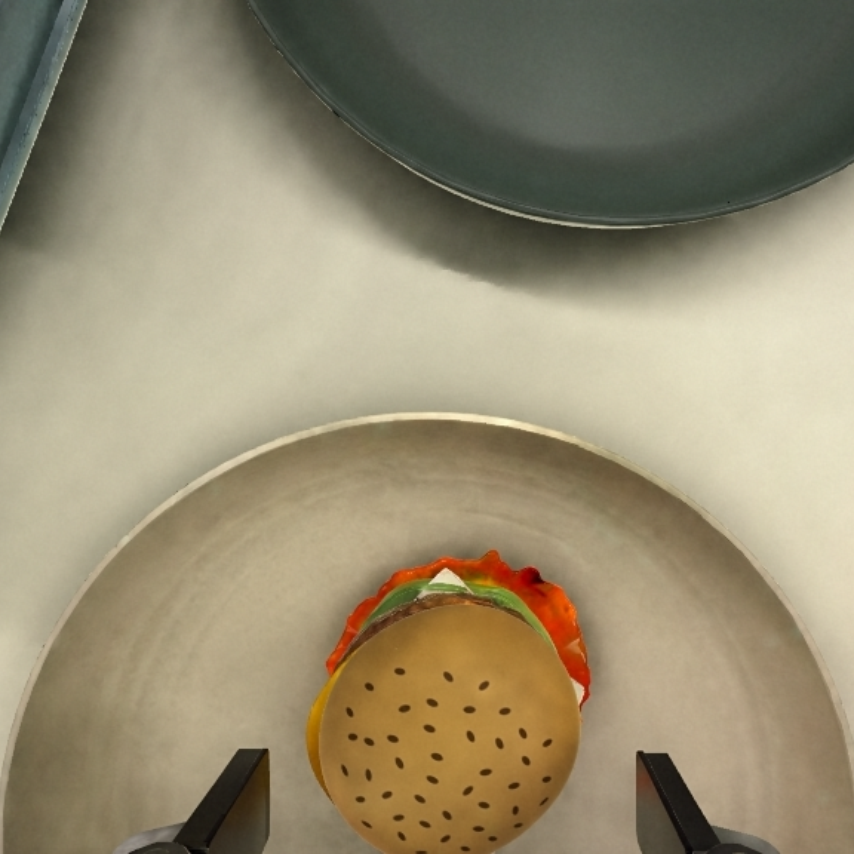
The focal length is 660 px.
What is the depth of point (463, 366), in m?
0.226
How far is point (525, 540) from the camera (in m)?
0.222
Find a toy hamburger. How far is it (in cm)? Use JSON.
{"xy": [455, 656], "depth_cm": 16.2}
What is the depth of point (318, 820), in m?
0.221
